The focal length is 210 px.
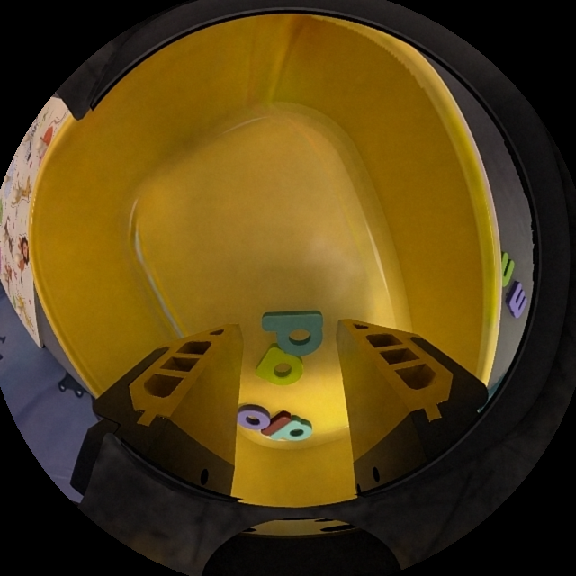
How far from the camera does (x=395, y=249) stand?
90 millimetres

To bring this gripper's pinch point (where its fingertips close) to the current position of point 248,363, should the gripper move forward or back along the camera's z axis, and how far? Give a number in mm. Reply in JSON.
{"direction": "forward", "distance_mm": 19}

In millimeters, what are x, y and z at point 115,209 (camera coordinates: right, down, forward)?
(-90, -41, 78)

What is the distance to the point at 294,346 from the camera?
0.105 m

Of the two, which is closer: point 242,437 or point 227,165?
point 227,165

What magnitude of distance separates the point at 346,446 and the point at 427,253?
0.145m

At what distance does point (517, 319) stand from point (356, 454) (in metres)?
0.209

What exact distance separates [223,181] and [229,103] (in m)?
0.038

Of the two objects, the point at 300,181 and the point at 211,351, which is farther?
the point at 300,181

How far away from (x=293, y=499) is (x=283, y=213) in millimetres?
183

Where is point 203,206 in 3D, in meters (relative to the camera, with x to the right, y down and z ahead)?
(-0.041, -0.039, 0.091)

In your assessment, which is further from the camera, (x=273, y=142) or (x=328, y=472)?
(x=328, y=472)

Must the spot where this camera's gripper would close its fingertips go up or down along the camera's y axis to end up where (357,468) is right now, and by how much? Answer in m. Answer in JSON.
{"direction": "down", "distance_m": 0.051}

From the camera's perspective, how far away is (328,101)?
0.061 metres

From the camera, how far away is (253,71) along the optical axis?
4.7 centimetres

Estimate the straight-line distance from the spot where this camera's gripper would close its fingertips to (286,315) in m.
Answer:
0.008

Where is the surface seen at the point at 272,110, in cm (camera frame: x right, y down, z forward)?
(-0.7, -8.4, 7.4)

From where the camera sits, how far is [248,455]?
11.9 cm

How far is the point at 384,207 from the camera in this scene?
0.269ft

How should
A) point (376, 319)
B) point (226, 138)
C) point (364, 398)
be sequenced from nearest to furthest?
point (364, 398) → point (226, 138) → point (376, 319)

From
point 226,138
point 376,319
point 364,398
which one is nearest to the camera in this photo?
point 364,398

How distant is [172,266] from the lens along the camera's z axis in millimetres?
99

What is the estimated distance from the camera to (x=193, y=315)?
107 mm

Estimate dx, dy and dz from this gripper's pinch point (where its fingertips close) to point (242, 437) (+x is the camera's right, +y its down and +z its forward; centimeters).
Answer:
(-3.5, 9.2, 3.0)

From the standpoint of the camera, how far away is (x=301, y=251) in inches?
3.84

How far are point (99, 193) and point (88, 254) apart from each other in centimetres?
3.0

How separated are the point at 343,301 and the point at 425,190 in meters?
0.066
